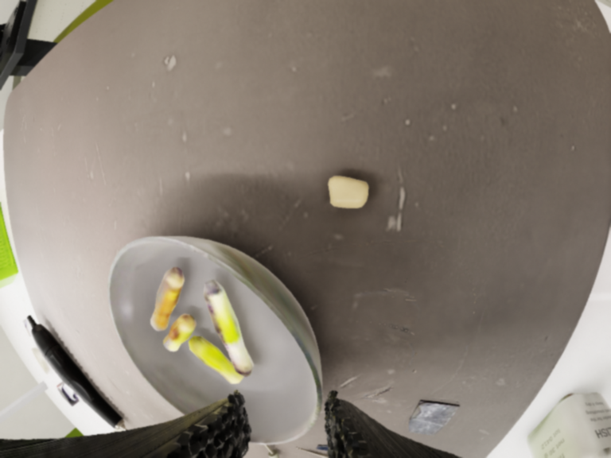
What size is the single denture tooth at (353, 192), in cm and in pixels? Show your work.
Physical span ≈ 1.1 cm
Endpoints: (329, 192), (368, 192)
Apparent span = 368 − 329 = 39 px
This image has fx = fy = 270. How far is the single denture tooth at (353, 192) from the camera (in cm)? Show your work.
Depth = focal length × physical span / apparent span = 270 × 1.1 / 39 = 7.6 cm
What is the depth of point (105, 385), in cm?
19.0
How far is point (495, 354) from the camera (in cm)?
7.6
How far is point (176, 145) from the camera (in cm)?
9.2
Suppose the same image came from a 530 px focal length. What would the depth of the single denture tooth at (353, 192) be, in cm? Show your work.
Depth = focal length × physical span / apparent span = 530 × 1.1 / 39 = 14.9 cm
